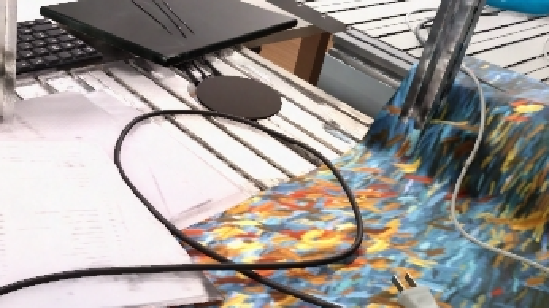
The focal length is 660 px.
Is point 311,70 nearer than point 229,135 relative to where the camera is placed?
No

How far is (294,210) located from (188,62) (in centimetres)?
29.9

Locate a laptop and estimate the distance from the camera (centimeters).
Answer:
[113, 15], 84.5 centimeters

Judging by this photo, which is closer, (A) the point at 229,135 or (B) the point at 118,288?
(B) the point at 118,288

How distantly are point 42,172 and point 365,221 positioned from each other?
278 millimetres

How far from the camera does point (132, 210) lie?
51.6cm

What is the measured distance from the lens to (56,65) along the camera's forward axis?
2.345ft

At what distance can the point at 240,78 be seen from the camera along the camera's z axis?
0.785 metres

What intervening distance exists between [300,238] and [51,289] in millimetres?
207

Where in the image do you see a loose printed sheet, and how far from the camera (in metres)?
(178, 221), 0.528 metres

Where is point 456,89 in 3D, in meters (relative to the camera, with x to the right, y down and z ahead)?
(0.183, -0.067, 0.703)

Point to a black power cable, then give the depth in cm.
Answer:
(227, 265), 47.8 cm

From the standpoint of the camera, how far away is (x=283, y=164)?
64.5 cm

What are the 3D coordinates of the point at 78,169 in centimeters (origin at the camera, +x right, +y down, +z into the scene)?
(-16.4, 1.3, 54.2)

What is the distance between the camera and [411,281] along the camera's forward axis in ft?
1.703

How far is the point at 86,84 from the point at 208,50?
17.3 cm

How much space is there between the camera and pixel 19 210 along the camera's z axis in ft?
1.583

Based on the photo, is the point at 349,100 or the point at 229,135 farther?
the point at 349,100

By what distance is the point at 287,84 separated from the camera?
2.648ft

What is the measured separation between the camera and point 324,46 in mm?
1244
